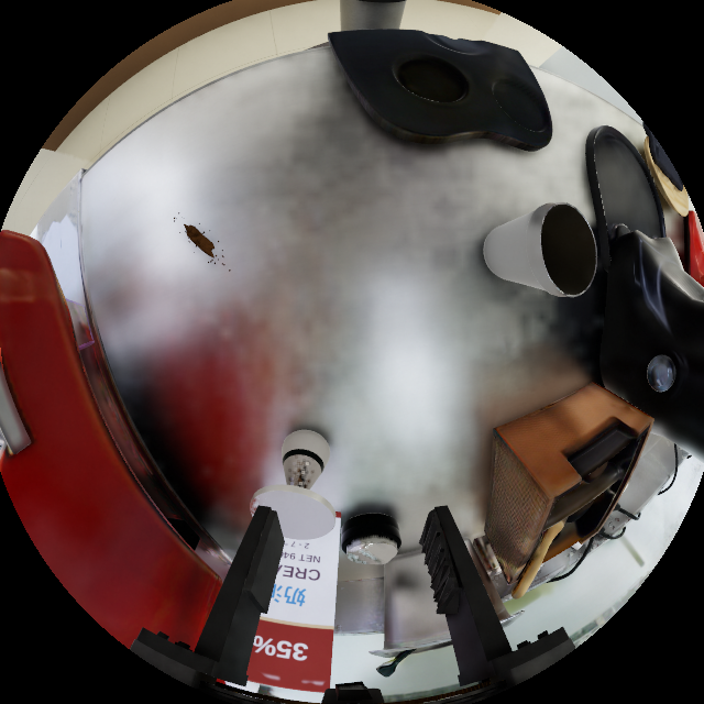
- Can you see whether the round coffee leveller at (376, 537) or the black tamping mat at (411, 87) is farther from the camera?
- the round coffee leveller
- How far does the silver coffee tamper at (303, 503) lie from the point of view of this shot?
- 13.5 centimetres
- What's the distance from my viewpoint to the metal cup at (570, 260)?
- 12.1 centimetres
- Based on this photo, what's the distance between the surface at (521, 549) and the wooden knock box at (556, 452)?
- 10.9 centimetres
